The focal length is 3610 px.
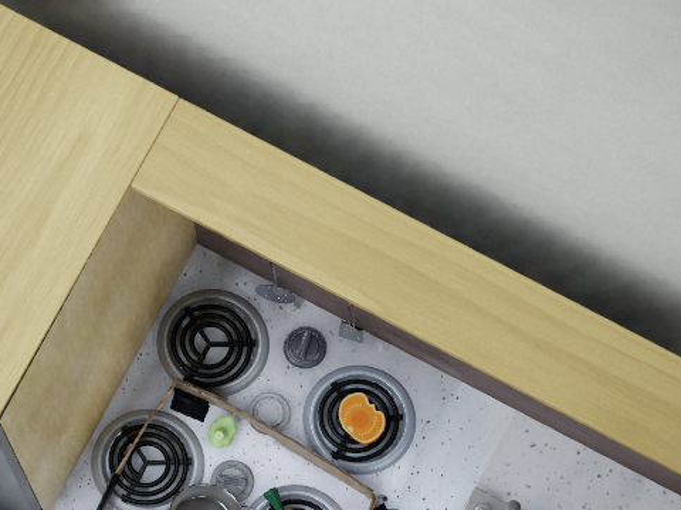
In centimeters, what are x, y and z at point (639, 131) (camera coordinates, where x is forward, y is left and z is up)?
(341.9, -28.3, 11.8)

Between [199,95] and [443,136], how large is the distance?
0.470 metres

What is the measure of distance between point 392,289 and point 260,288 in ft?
2.103

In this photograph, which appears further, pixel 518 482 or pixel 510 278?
pixel 518 482

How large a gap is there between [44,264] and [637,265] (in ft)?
2.085

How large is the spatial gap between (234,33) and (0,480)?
2.179ft

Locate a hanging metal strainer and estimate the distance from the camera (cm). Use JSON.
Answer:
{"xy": [277, 298], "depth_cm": 446.0}

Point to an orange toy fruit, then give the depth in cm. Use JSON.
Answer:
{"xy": [361, 429], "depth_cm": 442.2}

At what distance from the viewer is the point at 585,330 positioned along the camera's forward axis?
381.1 cm

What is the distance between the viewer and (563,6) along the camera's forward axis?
3.185 metres

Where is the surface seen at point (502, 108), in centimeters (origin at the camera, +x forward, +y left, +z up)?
(358.3, -16.1, 14.6)

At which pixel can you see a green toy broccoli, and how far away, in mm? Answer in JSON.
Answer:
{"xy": [226, 435], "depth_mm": 4435}

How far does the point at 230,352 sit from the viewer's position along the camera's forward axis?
14.646 feet

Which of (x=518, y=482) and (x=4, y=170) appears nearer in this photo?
(x=4, y=170)

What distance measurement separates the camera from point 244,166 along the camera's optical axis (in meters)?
3.850

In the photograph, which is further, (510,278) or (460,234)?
(460,234)

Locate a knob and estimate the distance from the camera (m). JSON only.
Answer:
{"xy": [300, 354], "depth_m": 4.463}

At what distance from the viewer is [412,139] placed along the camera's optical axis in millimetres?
3873

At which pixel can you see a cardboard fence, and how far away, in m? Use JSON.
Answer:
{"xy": [308, 452], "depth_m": 4.415}

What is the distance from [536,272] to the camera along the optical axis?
4140 mm

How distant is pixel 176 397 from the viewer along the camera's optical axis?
4.468 meters

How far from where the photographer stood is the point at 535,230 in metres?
3.964
